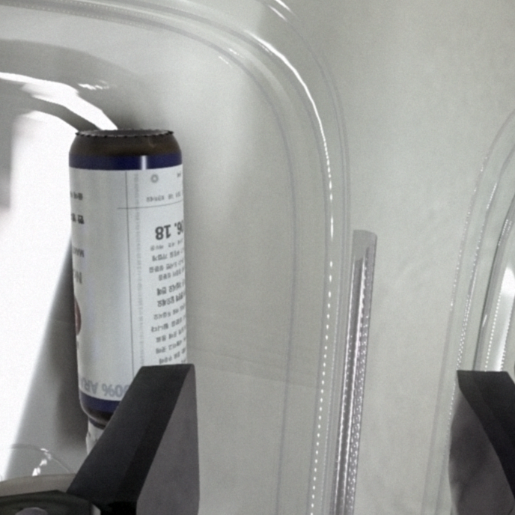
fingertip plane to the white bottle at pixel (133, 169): 61 mm
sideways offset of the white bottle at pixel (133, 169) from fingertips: 37 mm to the left
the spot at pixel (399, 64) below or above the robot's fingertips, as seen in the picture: Above
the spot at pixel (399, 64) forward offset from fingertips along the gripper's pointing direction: 130 mm
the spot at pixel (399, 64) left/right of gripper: Right
